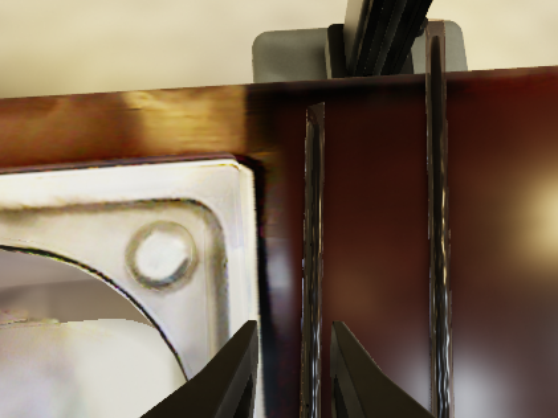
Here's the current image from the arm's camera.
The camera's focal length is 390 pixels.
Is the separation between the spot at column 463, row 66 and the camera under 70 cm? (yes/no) No.
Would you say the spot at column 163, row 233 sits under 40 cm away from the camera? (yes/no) Yes.
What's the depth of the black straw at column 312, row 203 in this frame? 19 cm.
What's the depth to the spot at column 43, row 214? 20 cm.
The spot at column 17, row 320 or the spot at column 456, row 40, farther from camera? The spot at column 456, row 40.
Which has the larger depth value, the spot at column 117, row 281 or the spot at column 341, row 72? The spot at column 341, row 72.
